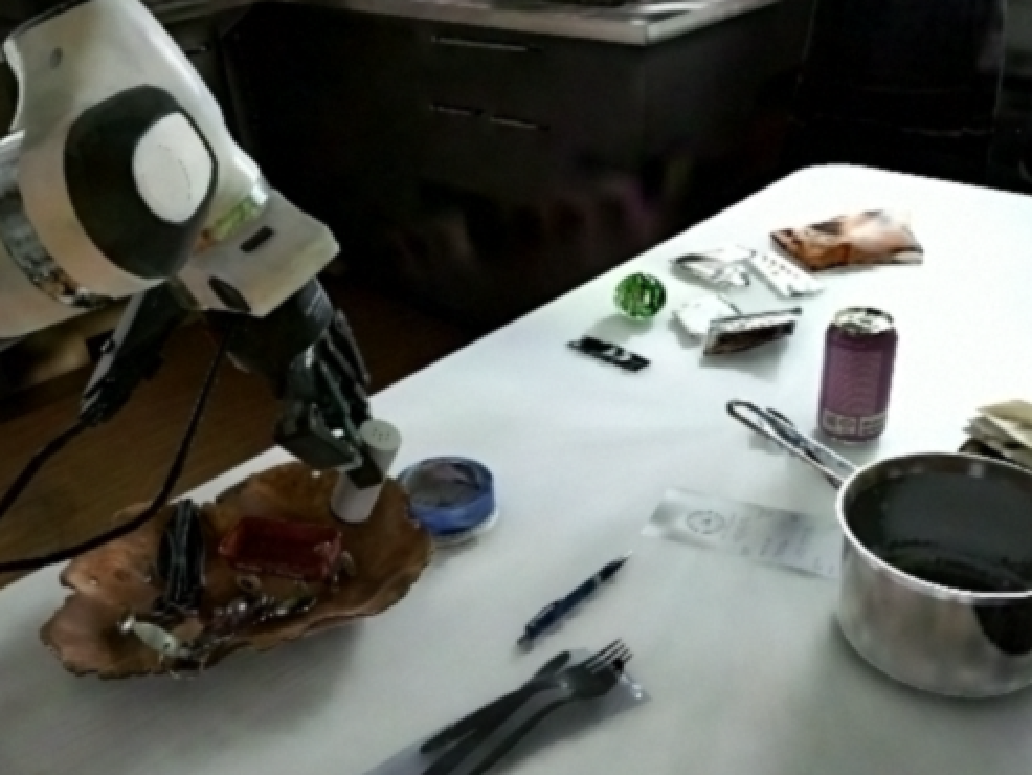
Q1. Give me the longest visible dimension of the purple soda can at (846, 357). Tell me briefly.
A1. 5.1in or so.

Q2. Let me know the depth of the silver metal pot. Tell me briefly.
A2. Approximately 33.6in.

